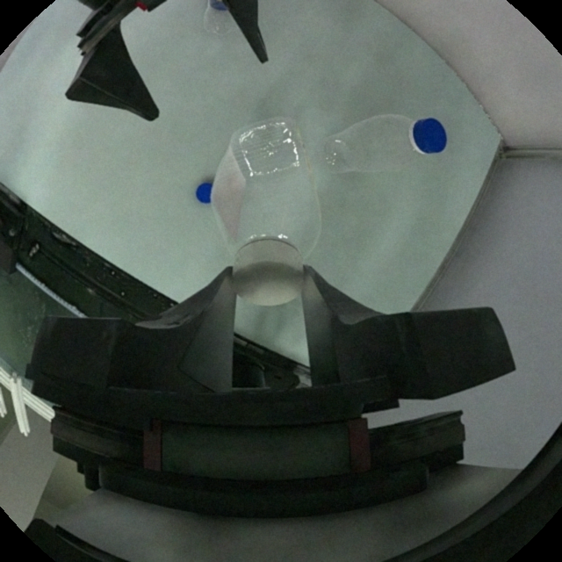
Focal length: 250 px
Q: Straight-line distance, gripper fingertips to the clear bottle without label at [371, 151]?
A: Approximately 16.2 cm.
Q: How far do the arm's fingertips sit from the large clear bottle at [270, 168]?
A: Approximately 6.7 cm.
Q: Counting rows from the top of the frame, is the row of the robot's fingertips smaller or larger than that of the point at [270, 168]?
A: Larger.
